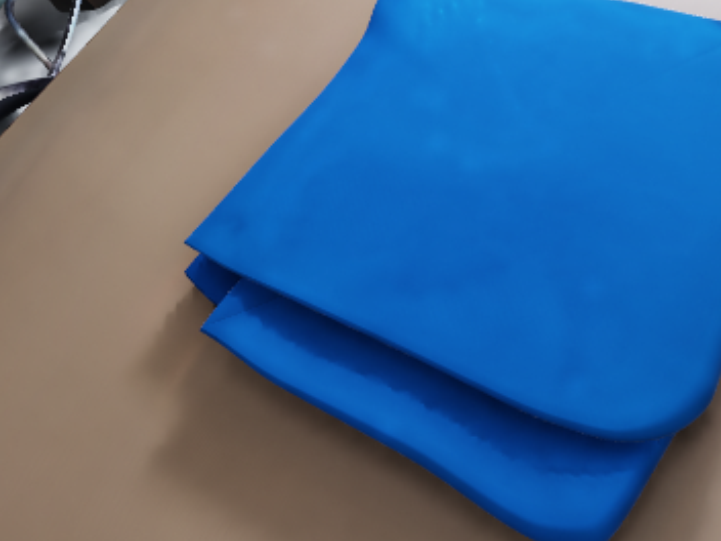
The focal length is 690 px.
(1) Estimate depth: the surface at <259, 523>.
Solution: Somewhere near 24.5 centimeters.
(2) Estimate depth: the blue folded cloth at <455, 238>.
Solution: Somewhere near 24.0 centimeters.
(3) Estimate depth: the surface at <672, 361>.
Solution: Somewhere near 20.2 centimeters.
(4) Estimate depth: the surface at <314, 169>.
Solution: Somewhere near 27.1 centimeters.
